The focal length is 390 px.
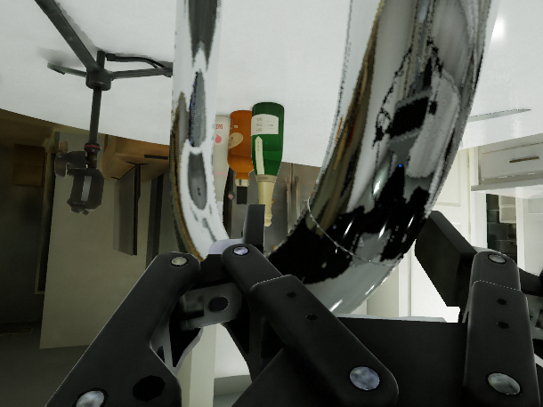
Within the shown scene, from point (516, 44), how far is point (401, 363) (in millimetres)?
771

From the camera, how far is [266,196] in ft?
3.261

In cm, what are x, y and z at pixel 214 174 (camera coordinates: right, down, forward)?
(-16.0, -8.2, 109.7)

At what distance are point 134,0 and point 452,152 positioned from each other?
605mm

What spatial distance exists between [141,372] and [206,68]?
245 mm

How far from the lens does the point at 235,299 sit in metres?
0.119

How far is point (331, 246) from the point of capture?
0.122 meters

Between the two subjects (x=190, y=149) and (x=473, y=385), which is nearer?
(x=473, y=385)

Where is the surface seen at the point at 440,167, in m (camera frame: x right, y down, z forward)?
(0.046, -0.010, 0.108)

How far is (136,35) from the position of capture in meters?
0.681

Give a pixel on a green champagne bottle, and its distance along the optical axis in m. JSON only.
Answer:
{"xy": [262, 144], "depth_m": 0.980}

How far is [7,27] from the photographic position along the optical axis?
2.178 feet

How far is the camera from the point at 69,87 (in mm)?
939

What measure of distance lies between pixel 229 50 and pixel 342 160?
0.673 meters

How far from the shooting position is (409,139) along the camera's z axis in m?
0.104

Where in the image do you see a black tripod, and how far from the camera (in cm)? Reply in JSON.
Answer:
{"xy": [93, 184], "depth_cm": 70.4}

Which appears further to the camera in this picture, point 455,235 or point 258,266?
point 455,235

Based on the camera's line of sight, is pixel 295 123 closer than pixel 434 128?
No

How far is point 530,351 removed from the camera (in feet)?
0.262
